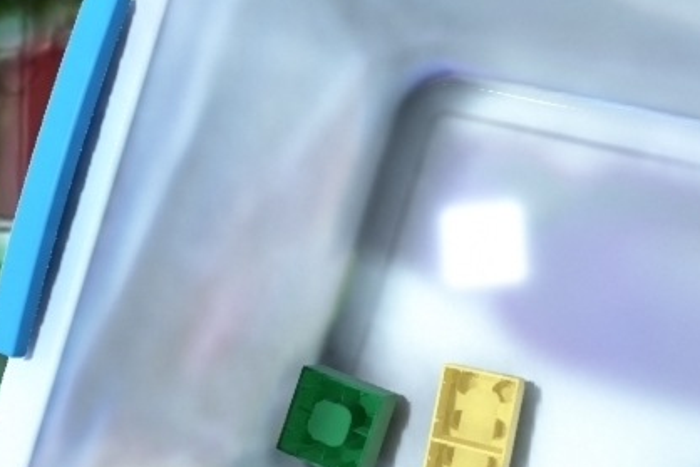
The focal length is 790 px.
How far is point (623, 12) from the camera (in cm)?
18.2
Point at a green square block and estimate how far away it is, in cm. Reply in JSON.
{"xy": [330, 429], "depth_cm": 24.0}
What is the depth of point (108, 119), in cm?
15.1
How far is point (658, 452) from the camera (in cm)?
22.5
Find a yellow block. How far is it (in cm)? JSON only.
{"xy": [478, 424], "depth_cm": 23.5}
